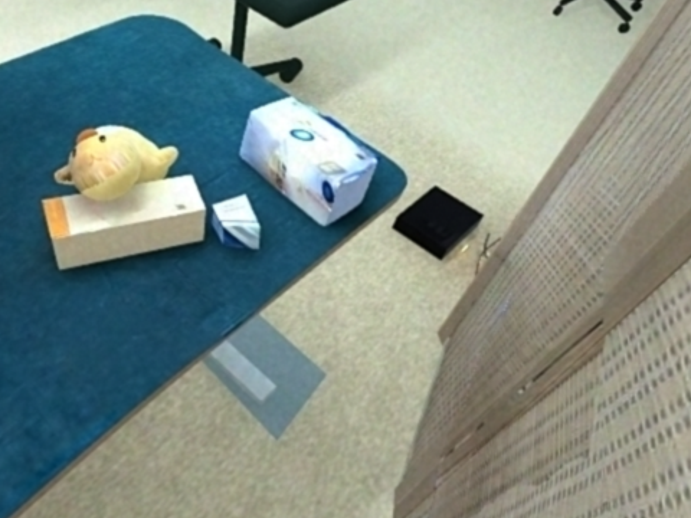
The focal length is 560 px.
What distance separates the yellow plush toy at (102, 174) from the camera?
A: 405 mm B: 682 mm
B
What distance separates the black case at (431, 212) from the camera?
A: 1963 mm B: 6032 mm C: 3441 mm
A
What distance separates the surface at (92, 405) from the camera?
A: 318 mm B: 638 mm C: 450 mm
B
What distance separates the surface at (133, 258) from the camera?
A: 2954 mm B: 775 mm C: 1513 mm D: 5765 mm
B
